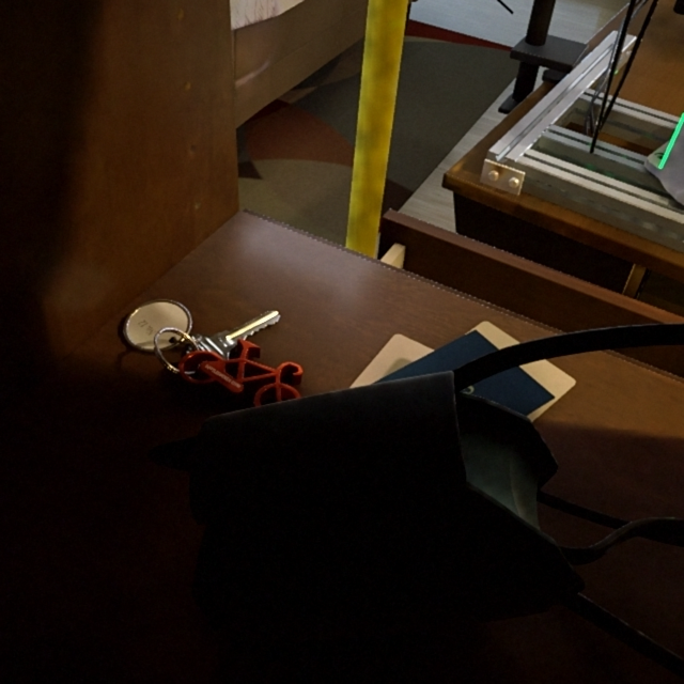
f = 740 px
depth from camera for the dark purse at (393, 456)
0.166 metres

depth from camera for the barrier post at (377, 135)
1.309 metres

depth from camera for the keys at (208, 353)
0.324 metres

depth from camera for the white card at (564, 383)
0.333 metres

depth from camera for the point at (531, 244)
0.971 metres

